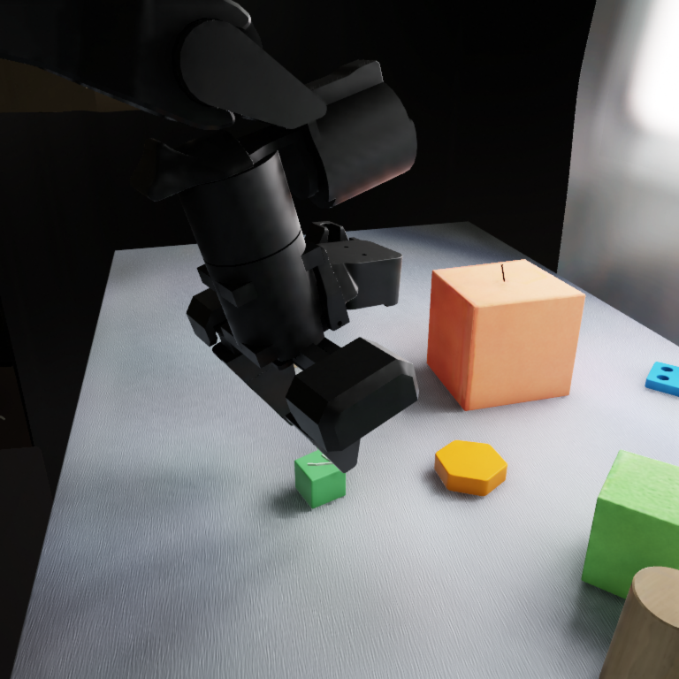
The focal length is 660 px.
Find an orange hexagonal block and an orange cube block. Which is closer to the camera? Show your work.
Orange hexagonal block: at (485, 469), depth ≈ 46.8 cm
Orange cube block: at (476, 320), depth ≈ 53.2 cm
Depths: 46.8 < 53.2
Answer: orange hexagonal block
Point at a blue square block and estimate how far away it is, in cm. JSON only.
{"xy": [656, 381], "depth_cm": 59.6}
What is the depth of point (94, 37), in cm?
27.3
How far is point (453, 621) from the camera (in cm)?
36.4
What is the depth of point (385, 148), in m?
0.358
